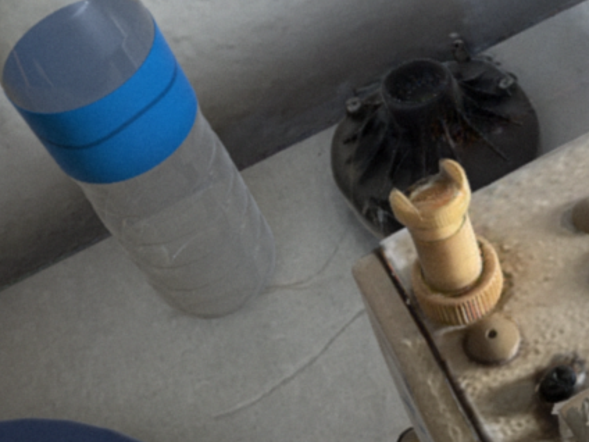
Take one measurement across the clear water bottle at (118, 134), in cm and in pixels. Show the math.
Actual span ~ 6.3 cm
Edge pixels: (66, 174), (189, 82)
Apparent span = sqrt((189 - 66)**2 + (174 - 82)**2) = 154 px
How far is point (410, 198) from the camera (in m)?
0.227
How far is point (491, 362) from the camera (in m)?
0.237
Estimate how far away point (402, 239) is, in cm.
26.5
